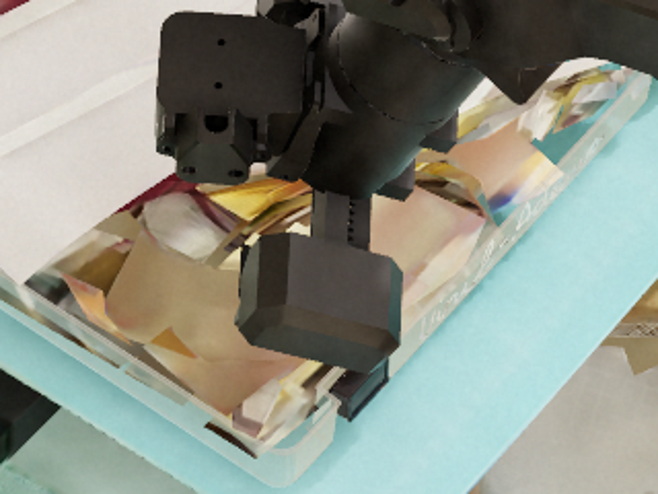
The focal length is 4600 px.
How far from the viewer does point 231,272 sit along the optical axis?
6.394 ft

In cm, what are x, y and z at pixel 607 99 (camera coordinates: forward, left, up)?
(202.1, -12.2, 6.5)

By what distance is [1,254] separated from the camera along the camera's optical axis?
1949mm

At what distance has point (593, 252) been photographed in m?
2.00

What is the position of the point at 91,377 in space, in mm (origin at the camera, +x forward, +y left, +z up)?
(1971, 101, -56)

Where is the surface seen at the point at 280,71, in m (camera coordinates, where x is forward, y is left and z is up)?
(1.809, 0.019, 0.069)

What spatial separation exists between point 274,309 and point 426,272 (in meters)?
0.18

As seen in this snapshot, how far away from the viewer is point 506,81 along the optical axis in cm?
174.6

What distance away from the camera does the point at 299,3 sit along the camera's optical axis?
1.87 meters

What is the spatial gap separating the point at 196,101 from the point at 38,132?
0.651ft

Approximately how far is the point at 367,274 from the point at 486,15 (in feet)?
0.54

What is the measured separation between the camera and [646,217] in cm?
201.2

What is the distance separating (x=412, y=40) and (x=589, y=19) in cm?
10.0

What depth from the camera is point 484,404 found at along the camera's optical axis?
1.96 meters

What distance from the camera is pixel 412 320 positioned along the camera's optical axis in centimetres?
195.7

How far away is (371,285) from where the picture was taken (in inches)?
71.39
